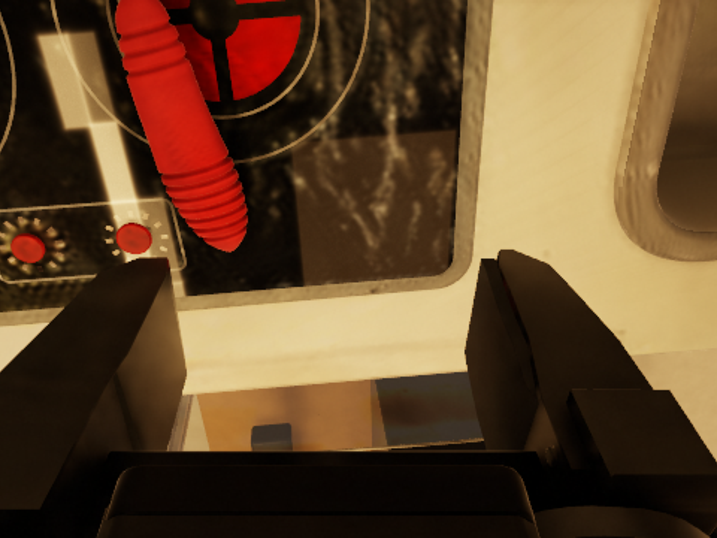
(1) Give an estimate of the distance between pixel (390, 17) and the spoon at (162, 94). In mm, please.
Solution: about 70 mm
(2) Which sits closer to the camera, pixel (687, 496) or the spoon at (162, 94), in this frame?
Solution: pixel (687, 496)
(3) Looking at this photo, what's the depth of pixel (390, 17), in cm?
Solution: about 17 cm
